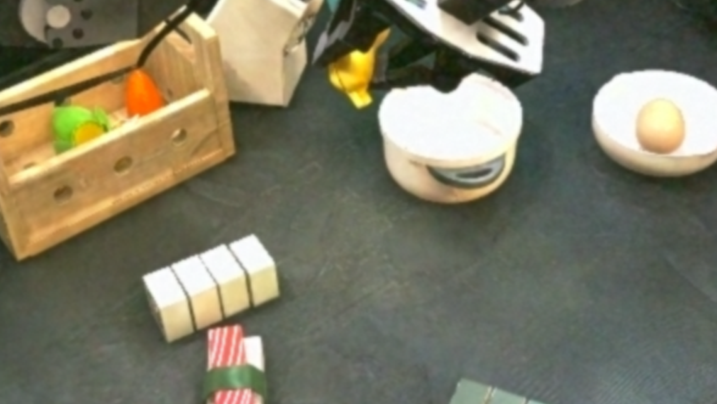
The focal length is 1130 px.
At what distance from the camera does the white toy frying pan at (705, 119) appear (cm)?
96.6
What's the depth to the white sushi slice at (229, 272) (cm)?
81.6
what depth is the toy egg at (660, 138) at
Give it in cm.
91.5
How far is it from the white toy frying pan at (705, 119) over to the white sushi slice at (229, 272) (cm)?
43.4
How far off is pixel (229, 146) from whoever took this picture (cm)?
96.0
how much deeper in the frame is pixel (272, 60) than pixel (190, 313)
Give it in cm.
15.2
